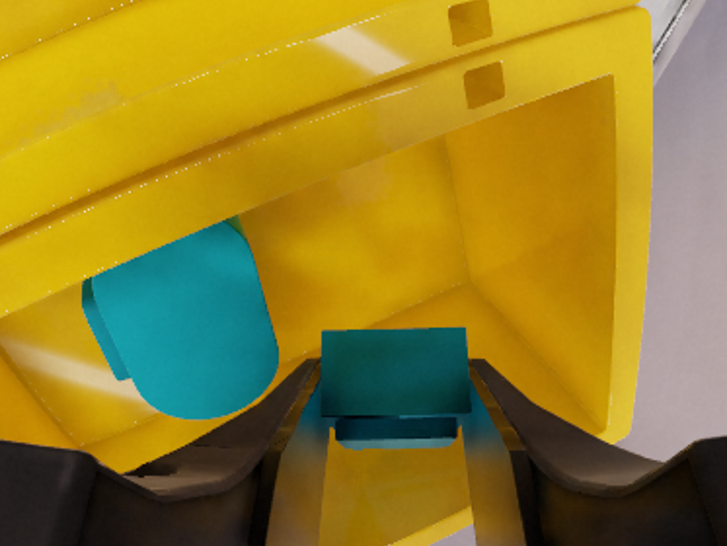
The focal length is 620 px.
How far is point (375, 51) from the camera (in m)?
0.079
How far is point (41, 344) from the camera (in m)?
0.159
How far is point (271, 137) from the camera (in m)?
0.079
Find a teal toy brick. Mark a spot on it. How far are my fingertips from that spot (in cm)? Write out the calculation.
Where the fingertips would meet: pixel (394, 352), depth ≈ 14.3 cm
Teal toy brick: pixel (412, 365), depth ≈ 13.0 cm
Ahead = object depth − fingertip depth = 13.0 − 14.3 = -1.3 cm
Right of the fingertips ≈ 0.4 cm
Down from the fingertips ≈ 0.0 cm
Distance = √(ahead² + right² + down²) = √((-1.3)² + 0.4² + 0.0²) = 1.4 cm
